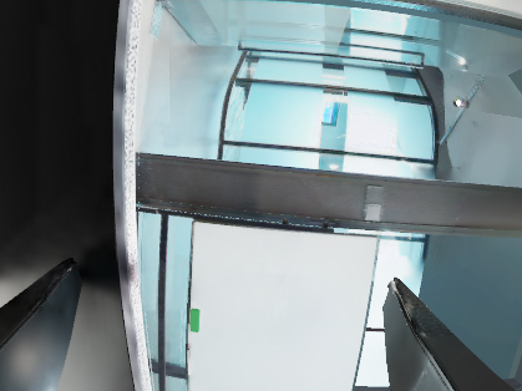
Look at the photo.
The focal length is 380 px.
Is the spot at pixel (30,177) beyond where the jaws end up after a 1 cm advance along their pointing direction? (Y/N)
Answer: Y.
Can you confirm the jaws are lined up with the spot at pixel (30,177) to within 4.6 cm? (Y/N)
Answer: N.
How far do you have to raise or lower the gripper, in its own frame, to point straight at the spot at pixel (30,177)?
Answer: Up by 2.4 cm.
